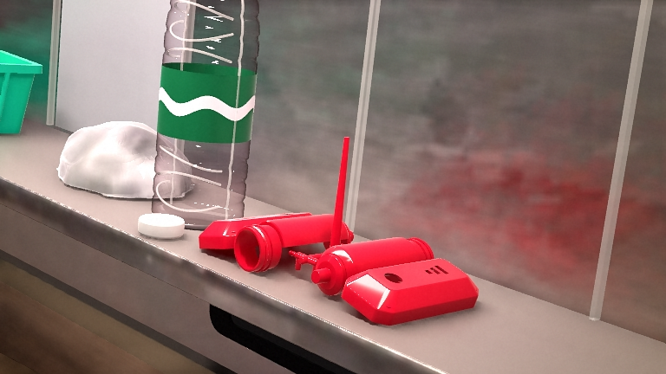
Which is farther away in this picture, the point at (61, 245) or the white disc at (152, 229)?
The point at (61, 245)

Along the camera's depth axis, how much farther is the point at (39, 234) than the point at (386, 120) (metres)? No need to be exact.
0.47 meters

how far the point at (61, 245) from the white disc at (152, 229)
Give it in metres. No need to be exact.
0.52 meters

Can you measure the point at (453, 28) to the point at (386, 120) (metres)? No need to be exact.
0.09 meters

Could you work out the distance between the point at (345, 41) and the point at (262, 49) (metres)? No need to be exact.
0.10 meters

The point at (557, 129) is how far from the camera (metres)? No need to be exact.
0.69 meters

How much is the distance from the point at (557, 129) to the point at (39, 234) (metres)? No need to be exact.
0.76 meters

